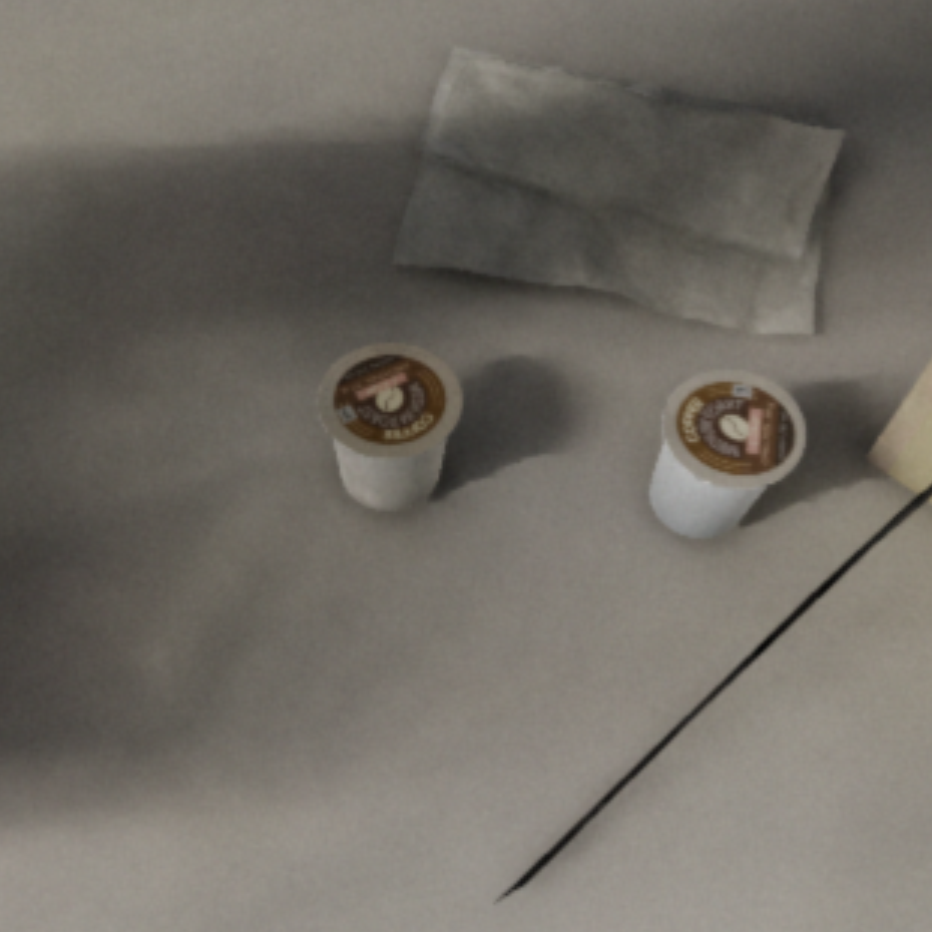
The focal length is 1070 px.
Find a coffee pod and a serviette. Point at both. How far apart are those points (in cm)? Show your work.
Coffee pod: at (708, 494), depth ≈ 35.9 cm
Serviette: at (747, 248), depth ≈ 45.5 cm
Offset across the image ≈ 12.1 cm
Depth offset = 45.5 - 35.9 = 9.6 cm
Straight-line distance = √(offset across the image² + depth offset²) = √(12.1² + 9.6²) = 15.4 cm
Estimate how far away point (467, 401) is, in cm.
42.3
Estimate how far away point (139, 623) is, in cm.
37.9
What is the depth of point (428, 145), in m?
0.49
